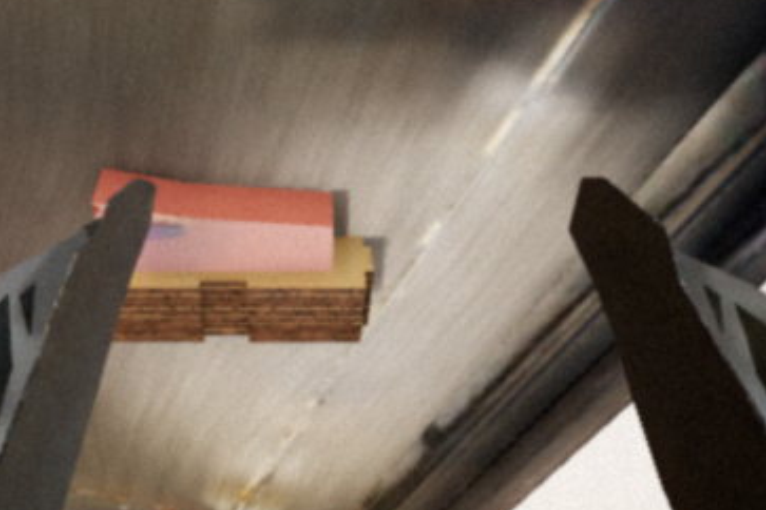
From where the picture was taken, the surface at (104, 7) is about 19 cm away.
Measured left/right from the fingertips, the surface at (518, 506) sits 7 cm to the right.
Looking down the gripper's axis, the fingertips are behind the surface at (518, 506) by 3 cm.
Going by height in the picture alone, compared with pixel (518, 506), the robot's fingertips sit higher.
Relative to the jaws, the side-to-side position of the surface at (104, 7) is 6 cm to the left.
